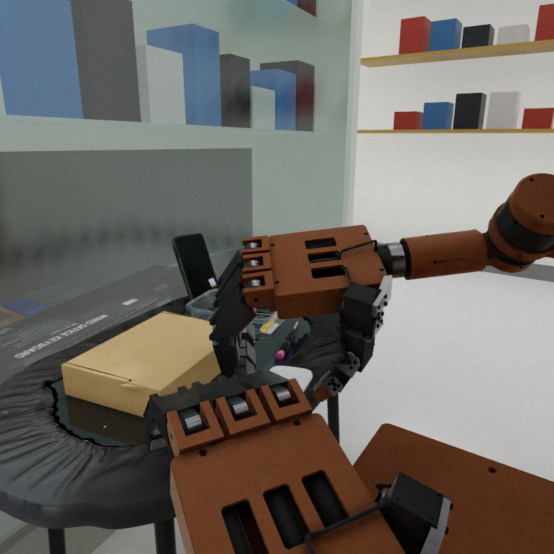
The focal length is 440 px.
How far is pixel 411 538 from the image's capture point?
29.0 cm

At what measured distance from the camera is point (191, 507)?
27.2cm

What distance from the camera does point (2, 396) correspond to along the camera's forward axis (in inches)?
22.92

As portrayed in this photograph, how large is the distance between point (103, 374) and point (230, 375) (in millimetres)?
160

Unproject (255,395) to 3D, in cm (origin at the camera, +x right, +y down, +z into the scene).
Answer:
(-1.7, 9.1, 34.2)

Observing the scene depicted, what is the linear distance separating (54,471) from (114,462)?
0.186 feet

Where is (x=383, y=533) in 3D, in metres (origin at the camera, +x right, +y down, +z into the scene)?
(0.066, 0.159, 0.276)

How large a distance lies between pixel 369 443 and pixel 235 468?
42.0 cm

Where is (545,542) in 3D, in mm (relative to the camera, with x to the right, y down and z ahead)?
(304, 301, 498)

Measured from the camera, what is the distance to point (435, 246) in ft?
1.62

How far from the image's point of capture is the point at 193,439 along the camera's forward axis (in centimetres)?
30.5

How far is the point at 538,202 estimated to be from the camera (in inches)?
16.92

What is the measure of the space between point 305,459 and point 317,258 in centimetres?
27.5

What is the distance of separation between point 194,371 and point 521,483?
0.46 meters

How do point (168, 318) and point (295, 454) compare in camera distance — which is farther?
point (168, 318)

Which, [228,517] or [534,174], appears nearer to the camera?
[228,517]

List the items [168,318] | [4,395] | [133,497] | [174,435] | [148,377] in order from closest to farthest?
[174,435] → [133,497] → [148,377] → [4,395] → [168,318]

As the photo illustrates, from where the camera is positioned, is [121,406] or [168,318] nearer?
[121,406]

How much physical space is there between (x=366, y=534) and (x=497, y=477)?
1.370ft

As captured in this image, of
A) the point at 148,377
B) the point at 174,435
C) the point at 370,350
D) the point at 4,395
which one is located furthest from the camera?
the point at 4,395

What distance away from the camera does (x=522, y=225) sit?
439 millimetres

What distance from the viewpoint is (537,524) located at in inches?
20.52

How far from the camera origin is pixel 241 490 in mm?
285
